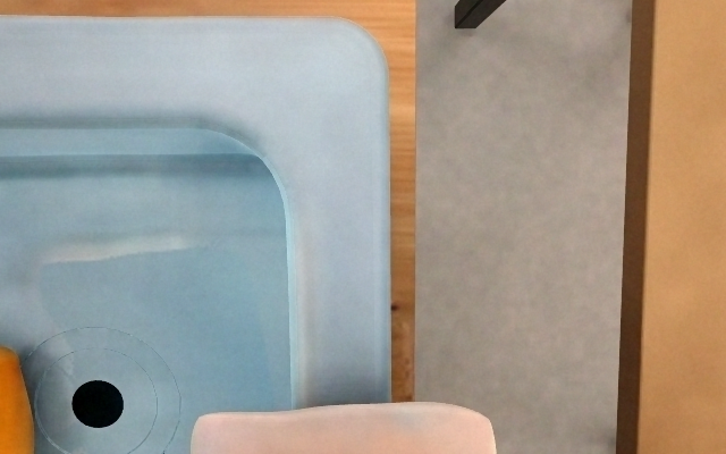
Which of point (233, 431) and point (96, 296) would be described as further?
point (96, 296)

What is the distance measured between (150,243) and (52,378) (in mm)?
63

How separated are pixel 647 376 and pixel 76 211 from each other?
26.1cm

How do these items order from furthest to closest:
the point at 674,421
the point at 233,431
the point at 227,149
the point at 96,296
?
1. the point at 674,421
2. the point at 96,296
3. the point at 227,149
4. the point at 233,431

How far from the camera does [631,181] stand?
280 millimetres

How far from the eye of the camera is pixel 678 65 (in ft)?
0.85

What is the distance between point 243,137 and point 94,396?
150 mm

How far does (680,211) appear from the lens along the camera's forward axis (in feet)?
0.88

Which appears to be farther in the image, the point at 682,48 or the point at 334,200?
the point at 682,48

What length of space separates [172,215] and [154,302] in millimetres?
32

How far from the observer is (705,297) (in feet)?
0.90

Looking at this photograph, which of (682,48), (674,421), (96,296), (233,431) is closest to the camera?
(233,431)

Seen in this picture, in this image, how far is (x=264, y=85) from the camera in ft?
0.47

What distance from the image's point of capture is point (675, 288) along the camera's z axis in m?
0.27

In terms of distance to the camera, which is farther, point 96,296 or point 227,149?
point 96,296

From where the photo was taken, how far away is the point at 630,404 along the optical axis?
28.7cm

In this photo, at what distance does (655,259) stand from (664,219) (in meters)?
0.02

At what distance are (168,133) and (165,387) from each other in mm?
102

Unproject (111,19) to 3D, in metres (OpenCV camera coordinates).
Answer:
(-0.062, -0.051, 0.142)

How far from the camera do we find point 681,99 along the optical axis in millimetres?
260

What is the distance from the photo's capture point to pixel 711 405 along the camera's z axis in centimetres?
28.0

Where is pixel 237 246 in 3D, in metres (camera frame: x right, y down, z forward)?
(-0.045, 0.007, 0.203)

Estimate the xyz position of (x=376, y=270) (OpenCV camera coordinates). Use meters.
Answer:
(0.003, 0.011, 0.150)
